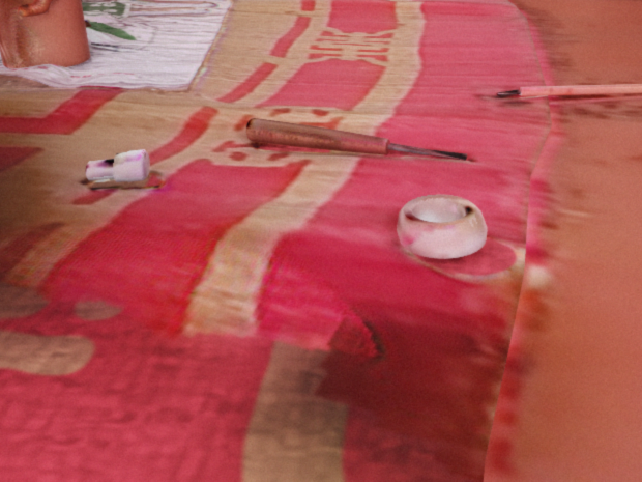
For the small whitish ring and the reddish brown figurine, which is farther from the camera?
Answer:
The more distant is the reddish brown figurine.
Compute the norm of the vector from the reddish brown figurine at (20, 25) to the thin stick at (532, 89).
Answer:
Somewhere around 47.0 centimeters.
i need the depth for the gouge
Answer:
57.5 centimeters, roughly.
